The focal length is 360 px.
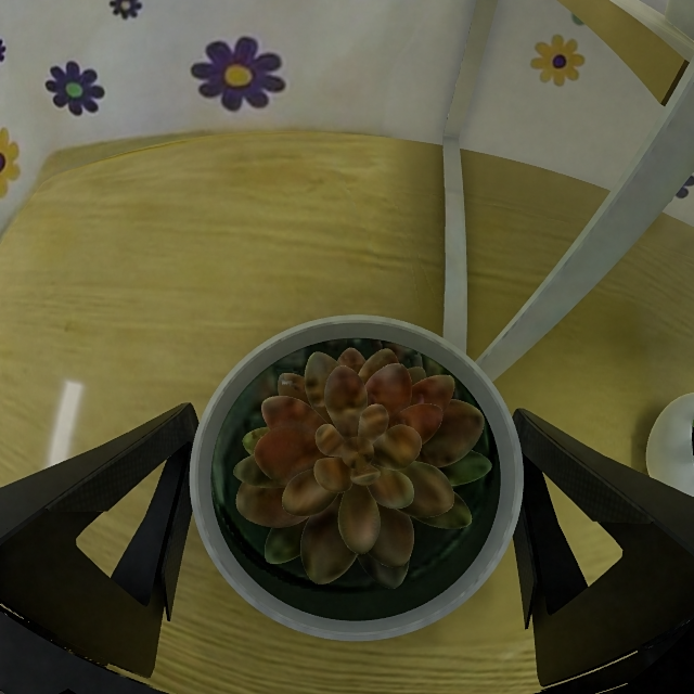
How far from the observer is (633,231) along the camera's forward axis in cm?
5.2

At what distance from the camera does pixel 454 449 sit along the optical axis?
8.7 centimetres

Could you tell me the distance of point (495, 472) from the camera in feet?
0.33

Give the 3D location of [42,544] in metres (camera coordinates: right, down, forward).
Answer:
(-0.051, 0.033, 0.038)

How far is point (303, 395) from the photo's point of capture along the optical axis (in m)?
0.10

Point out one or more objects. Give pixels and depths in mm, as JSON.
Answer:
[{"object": "red green succulent", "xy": [367, 532], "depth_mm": 71}]

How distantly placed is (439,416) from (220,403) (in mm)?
60

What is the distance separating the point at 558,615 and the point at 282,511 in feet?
0.24

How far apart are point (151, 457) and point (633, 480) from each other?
0.11 m

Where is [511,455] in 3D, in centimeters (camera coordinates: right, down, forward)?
(4.5, 3.0, 8.9)

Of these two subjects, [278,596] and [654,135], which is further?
[278,596]

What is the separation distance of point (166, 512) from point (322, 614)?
53mm

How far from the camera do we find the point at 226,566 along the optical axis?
76mm

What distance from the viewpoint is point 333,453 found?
81 mm

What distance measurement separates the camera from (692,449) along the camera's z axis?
0.355ft

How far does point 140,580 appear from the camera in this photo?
69mm

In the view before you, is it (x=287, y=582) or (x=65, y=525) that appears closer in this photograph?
(x=65, y=525)

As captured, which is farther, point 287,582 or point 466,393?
point 466,393
